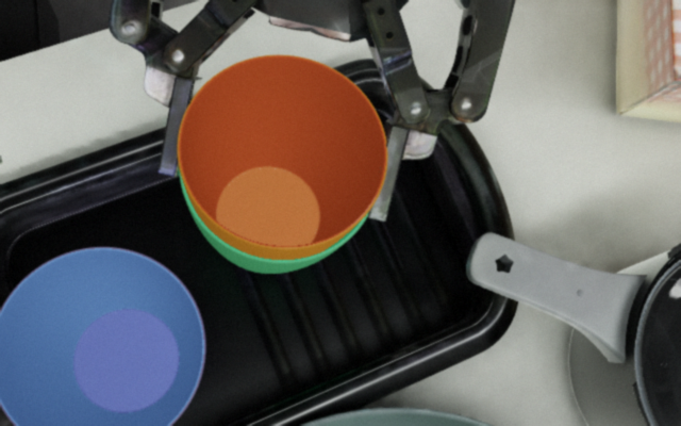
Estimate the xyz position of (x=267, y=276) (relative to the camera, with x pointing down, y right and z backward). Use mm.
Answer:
(31, -36, -387)

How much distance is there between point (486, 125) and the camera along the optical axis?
42.4 centimetres

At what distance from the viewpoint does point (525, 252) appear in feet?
1.094

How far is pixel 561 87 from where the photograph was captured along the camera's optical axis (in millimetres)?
435

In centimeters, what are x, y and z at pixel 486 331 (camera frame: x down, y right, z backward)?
(5.5, 6.8, -36.7)

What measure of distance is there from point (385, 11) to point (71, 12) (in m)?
1.048

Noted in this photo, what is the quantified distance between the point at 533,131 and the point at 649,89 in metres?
0.070

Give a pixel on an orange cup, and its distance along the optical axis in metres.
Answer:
(284,192), 0.370 metres

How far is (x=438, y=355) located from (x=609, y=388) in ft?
0.248

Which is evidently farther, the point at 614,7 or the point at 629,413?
the point at 614,7

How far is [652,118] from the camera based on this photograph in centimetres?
43.2

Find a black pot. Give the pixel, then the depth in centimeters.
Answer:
(564, 291), 33.1 centimeters

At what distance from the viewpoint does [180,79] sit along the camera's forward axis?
289mm

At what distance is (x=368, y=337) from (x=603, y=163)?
0.528ft

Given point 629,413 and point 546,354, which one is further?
point 546,354

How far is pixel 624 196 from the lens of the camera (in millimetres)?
425

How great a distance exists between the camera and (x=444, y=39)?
1.417 feet

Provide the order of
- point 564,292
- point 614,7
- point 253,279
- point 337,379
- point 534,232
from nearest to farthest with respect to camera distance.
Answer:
point 564,292, point 337,379, point 253,279, point 534,232, point 614,7

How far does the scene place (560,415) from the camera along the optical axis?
39.5 cm
